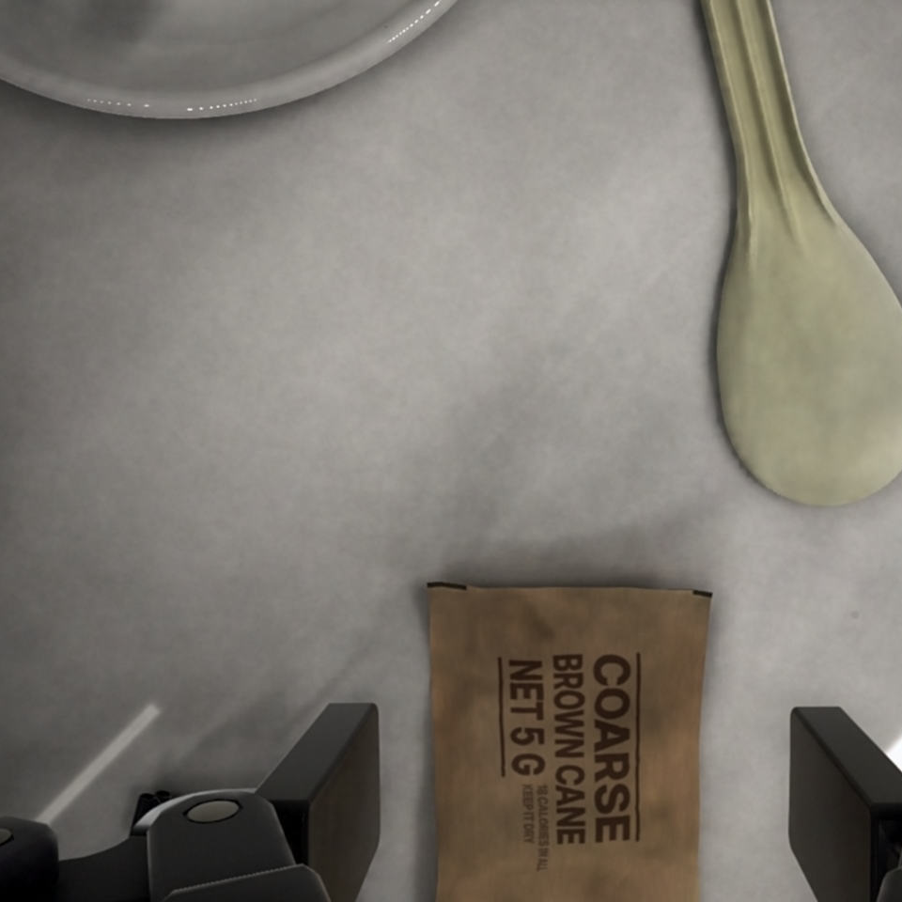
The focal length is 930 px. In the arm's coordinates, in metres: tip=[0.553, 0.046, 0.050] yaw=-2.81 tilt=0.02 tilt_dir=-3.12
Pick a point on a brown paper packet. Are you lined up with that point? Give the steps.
Brown paper packet: at (613, 782)
Spot straight below the gripper: (578, 718)
Gap right in the picture ≈ 0.006 m
Gap up in the picture ≈ -0.011 m
Picture right, in the arm's axes = (cos(yaw), sin(yaw)) = (cos(-2.81), sin(-2.81)) = (-0.946, -0.326)
Picture up, in the arm's axes = (-sin(yaw), cos(yaw)) = (0.326, -0.946)
Move = gap right × picture right + gap up × picture up = 0.006 × (-0.946, -0.326) + (-0.011) × (0.326, -0.946) = (-0.009, 0.008) m
New position = tip + move = (0.553, 0.046) + (-0.009, 0.008) = (0.544, 0.054) m
Distance to move = √((-0.009)² + 0.008²) = 0.012 m
Lined up (within 0.02 m)? 0.012 < 0.02, so yes
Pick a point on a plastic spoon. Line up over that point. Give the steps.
Plastic spoon: at (815, 419)
Spot straight below the gripper: (578, 718)
Gap right in the picture ≈ 0.040 m
Gap up in the picture ≈ 0.051 m
Picture right, in the arm's axes = (cos(yaw), sin(yaw)) = (cos(-2.81), sin(-2.81)) = (-0.946, -0.326)
Picture up, in the arm's axes = (-sin(yaw), cos(yaw)) = (0.326, -0.946)
Move = gap right × picture right + gap up × picture up = 0.040 × (-0.946, -0.326) + 0.051 × (0.326, -0.946) = (-0.021, -0.061) m
New position = tip + move = (0.553, 0.046) + (-0.021, -0.061) = (0.532, -0.015) m
Distance to move = √((-0.021)² + (-0.061)²) = 0.065 m
Lined up before the move (within 0.02 m)? 0.065 ≥ 0.02, so no
